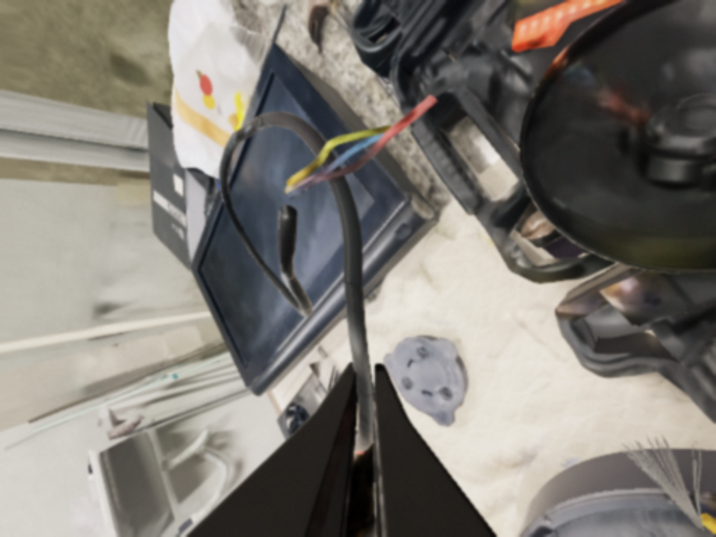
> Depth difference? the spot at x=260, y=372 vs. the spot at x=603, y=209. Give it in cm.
approximately 32.8 cm
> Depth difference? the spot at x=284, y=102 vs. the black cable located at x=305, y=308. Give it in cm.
approximately 22.4 cm
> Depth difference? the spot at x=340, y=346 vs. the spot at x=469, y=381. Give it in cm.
approximately 13.0 cm
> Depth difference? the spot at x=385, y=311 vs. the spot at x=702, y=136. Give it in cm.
approximately 23.9 cm
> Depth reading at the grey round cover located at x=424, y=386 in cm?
approximately 33.7 cm
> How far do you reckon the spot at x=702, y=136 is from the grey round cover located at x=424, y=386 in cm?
approximately 29.3 cm
